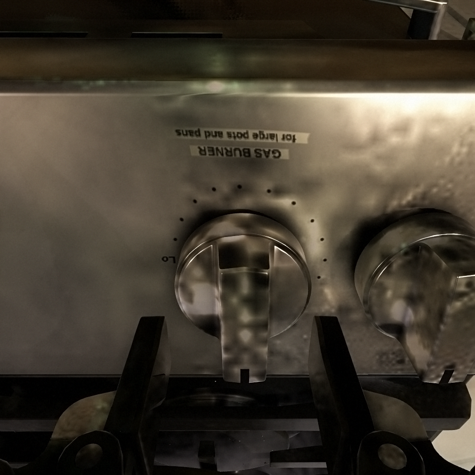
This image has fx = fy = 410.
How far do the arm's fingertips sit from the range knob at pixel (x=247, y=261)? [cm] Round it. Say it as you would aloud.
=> two centimetres
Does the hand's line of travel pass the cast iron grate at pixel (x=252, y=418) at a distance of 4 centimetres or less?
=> nope
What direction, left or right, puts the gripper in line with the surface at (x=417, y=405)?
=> right
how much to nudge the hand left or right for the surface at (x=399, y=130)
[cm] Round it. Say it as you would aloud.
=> five centimetres to the right
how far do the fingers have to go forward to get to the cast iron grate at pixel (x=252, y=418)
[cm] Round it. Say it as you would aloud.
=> three centimetres
